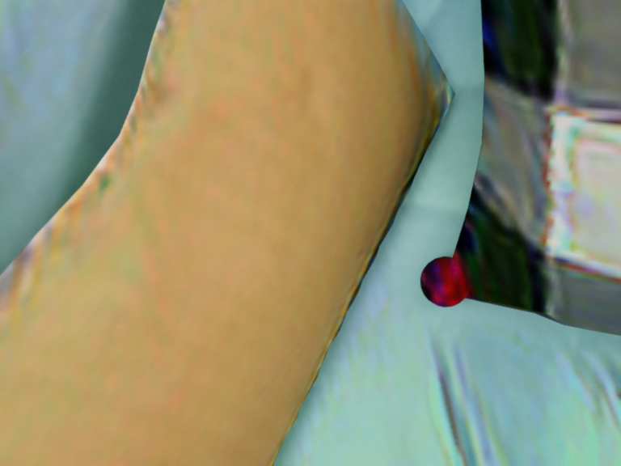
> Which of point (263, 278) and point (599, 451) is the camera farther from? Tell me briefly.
Point (599, 451) is more distant.
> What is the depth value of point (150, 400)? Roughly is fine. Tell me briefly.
Close to 26 cm.
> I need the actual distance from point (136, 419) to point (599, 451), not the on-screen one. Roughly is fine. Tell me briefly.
Best guess: 28 cm.
